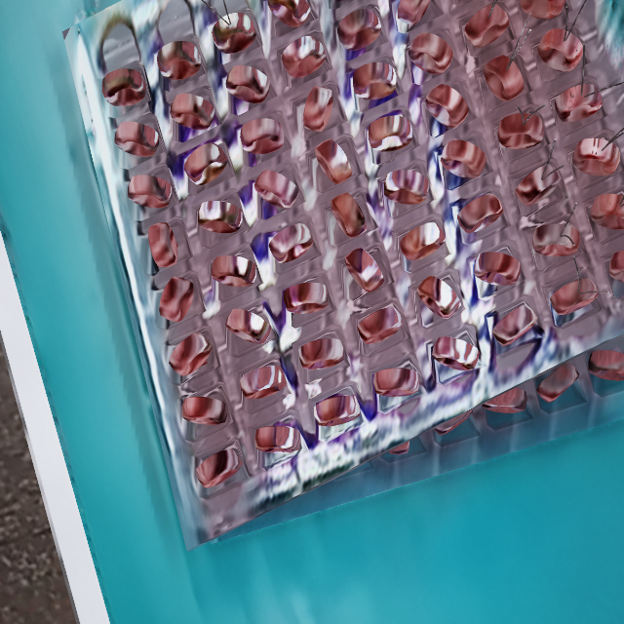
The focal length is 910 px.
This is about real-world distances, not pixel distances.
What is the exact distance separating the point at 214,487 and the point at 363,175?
20.1cm

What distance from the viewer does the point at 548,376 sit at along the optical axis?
1.720ft

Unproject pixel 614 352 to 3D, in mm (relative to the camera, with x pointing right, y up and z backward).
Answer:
(174, -23, -522)

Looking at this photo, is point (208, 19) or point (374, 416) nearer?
point (374, 416)

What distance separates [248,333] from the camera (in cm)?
51.2

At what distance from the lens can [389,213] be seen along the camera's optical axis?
0.534 metres

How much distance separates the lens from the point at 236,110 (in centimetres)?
55.2

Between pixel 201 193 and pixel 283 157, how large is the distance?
0.053 metres

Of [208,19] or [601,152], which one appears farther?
[208,19]

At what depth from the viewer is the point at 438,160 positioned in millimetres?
536

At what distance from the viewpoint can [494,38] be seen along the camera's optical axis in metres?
0.543

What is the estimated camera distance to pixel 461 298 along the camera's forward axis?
1.720 ft

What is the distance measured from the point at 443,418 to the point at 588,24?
0.810 feet

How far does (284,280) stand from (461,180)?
0.397 feet

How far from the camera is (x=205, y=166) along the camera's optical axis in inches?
20.71

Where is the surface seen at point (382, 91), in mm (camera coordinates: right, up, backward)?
(42, 131, -539)

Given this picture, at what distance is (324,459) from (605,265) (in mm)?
197

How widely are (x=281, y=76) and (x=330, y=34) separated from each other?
3.9cm

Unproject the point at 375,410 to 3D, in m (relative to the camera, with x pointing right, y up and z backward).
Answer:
(0.036, -0.056, -0.514)

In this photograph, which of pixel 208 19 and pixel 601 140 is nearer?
pixel 601 140

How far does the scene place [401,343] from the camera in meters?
0.518
